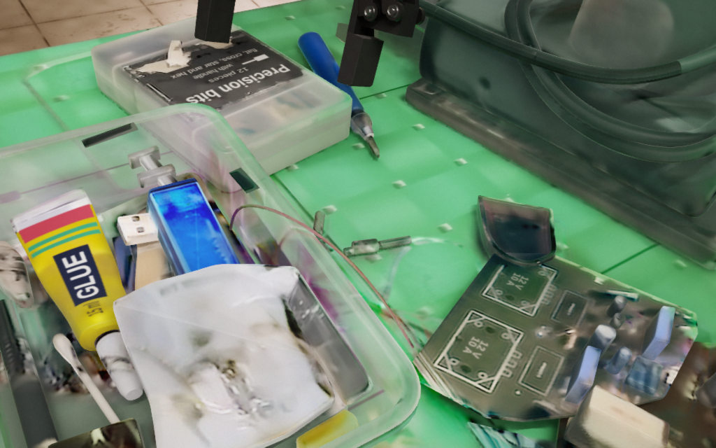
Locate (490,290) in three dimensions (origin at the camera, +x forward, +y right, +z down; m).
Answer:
(0.273, 0.054, 0.027)

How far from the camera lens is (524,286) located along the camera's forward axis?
277 mm

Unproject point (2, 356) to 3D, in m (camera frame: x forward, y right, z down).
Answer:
(0.227, -0.120, 0.045)

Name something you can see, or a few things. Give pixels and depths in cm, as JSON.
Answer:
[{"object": "white plastic packet", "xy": [180, 330], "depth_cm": 21.3}, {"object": "dark rod", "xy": [13, 342], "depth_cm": 22.8}, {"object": "yellow glue tube", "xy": [85, 276], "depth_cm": 24.3}, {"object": "dark circuit board", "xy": [512, 324], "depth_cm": 25.7}, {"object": "small black plastic casing", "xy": [536, 231], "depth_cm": 31.4}]

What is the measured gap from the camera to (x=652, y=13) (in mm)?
287

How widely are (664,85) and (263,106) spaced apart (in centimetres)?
18.6

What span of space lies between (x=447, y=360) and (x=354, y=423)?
5.0 cm

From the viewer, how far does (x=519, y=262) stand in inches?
11.35

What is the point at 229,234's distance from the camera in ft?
0.88

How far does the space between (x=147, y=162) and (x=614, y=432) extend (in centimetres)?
20.4

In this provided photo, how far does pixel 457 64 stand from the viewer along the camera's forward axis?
0.36m

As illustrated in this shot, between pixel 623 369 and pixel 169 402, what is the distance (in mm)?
158

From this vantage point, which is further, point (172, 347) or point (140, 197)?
point (140, 197)

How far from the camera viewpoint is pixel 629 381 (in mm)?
235

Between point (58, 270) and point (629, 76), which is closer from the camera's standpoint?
point (58, 270)

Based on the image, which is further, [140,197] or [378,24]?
[140,197]

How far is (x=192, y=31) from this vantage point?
0.38 m

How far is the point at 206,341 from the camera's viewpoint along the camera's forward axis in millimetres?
214
